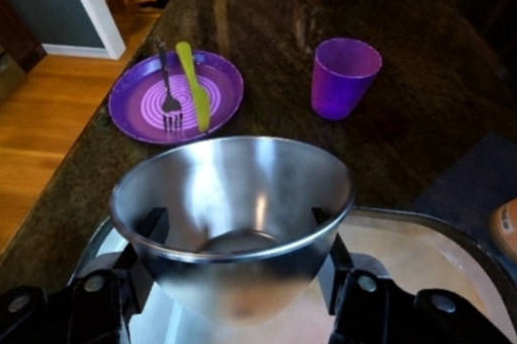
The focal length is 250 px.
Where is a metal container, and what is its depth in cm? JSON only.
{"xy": [254, 234], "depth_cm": 14.2}
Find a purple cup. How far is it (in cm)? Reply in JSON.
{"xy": [357, 64], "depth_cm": 33.1}
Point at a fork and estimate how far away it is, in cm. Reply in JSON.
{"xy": [167, 105], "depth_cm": 35.7}
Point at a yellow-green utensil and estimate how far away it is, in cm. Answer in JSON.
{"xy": [198, 94], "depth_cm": 36.0}
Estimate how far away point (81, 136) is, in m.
0.34
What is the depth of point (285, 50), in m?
0.45
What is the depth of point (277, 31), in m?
0.48
